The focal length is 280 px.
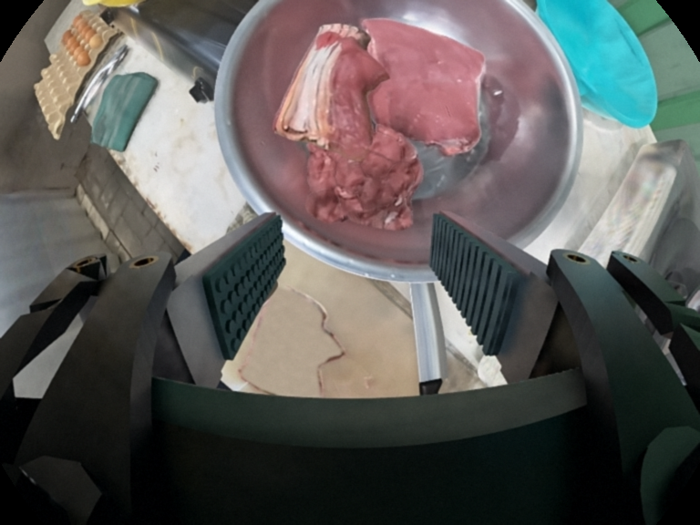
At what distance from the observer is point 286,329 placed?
275 mm

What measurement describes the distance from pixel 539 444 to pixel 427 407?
10mm

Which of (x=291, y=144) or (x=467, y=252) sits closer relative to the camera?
(x=467, y=252)

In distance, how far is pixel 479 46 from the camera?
207 mm

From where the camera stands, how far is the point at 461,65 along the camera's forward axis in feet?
0.606

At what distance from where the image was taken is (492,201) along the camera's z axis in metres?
0.228

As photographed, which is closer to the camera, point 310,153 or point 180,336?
point 180,336

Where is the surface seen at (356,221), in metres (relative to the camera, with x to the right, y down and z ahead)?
(0.006, -0.035, 0.233)

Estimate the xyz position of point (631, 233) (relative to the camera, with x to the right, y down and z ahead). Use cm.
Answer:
(25.6, -2.6, 15.9)

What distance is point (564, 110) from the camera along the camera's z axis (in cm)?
16.6

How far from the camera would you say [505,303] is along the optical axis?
0.053 metres

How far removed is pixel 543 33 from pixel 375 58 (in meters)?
0.165

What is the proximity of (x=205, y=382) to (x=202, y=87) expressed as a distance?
1.232 ft

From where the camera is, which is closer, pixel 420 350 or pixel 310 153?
pixel 310 153

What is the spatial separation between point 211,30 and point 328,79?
20.6 centimetres

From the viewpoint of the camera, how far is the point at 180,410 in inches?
0.78

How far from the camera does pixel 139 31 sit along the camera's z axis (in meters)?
0.260
